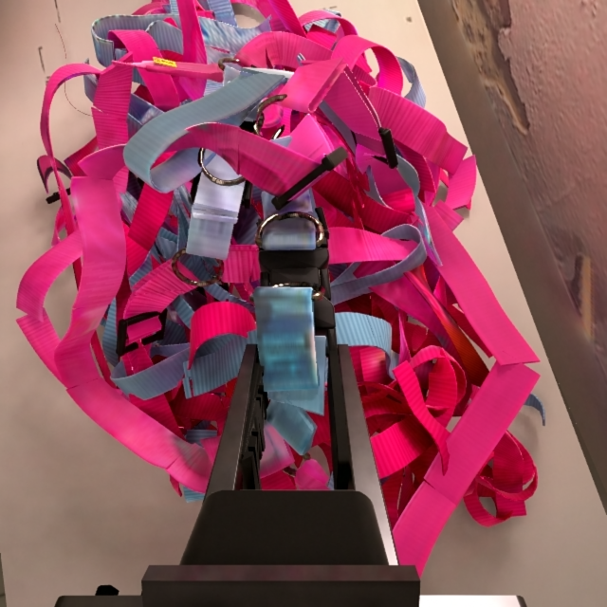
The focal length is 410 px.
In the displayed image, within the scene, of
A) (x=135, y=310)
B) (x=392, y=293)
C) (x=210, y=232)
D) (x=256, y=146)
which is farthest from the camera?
(x=392, y=293)

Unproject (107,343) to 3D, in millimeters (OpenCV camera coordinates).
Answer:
(-130, 27, 276)

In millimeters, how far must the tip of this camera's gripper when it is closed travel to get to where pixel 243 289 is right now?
145

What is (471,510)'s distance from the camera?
296 mm

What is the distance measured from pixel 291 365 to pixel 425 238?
0.146 m

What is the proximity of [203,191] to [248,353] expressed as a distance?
81 mm

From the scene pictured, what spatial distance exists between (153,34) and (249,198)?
201 mm

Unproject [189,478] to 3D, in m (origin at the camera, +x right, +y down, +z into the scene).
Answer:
(-0.055, 0.084, 0.199)

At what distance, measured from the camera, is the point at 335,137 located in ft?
0.961

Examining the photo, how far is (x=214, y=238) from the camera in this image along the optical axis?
0.631 feet

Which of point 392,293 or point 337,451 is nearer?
point 337,451

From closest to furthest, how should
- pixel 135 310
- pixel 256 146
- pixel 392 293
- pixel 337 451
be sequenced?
pixel 337 451
pixel 256 146
pixel 135 310
pixel 392 293

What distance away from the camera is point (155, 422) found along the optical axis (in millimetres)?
230

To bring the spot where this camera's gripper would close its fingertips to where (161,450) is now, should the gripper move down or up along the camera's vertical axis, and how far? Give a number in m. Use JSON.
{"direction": "down", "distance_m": 0.055}

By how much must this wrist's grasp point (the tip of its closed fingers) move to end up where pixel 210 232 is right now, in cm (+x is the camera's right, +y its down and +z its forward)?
(-4.1, -5.5, 4.0)

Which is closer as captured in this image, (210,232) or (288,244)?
(288,244)

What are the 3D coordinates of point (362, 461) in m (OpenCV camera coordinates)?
(0.015, 0.040, 0.104)

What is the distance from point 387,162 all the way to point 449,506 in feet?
0.555

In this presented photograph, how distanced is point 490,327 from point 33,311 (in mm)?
271

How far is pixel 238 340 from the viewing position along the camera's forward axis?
20.0cm

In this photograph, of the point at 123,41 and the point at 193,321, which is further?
the point at 123,41

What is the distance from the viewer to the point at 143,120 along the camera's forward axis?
0.281m

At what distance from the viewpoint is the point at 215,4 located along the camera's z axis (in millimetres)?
368

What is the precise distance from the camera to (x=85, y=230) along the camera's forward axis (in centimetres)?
18.3

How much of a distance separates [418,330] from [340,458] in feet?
0.703

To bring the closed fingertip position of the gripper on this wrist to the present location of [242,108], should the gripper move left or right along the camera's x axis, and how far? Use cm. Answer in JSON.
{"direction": "left", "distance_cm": 2.4}

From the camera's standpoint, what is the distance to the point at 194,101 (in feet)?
0.592
